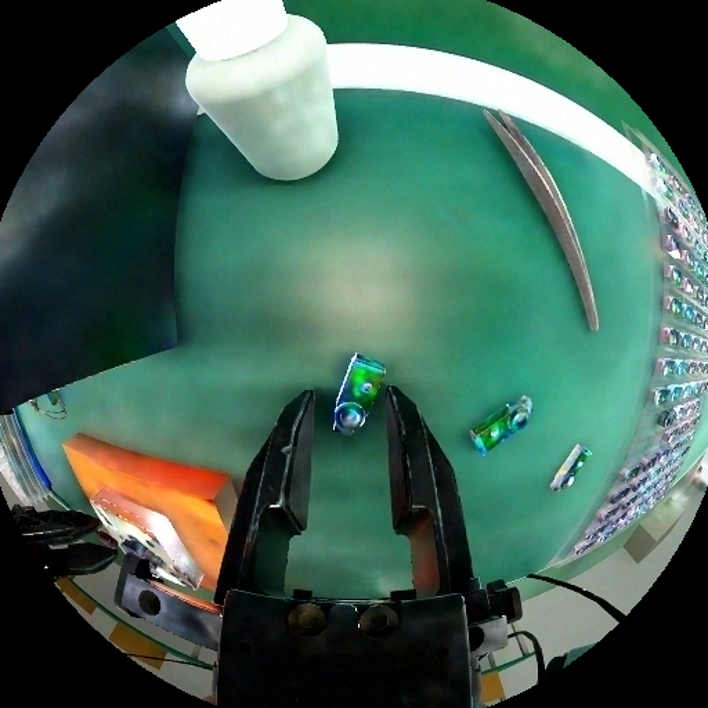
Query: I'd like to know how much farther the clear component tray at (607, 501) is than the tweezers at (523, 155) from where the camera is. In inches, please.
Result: 1.9
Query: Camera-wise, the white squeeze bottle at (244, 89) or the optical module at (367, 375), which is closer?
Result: white squeeze bottle
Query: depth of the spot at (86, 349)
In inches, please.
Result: 1.8
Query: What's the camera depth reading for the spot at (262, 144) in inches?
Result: 2.1
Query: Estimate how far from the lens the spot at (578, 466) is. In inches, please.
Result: 4.3
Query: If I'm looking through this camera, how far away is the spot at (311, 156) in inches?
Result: 2.7
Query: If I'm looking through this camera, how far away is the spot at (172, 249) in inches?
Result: 3.4
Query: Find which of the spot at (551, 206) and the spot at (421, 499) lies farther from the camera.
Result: spot at (551, 206)
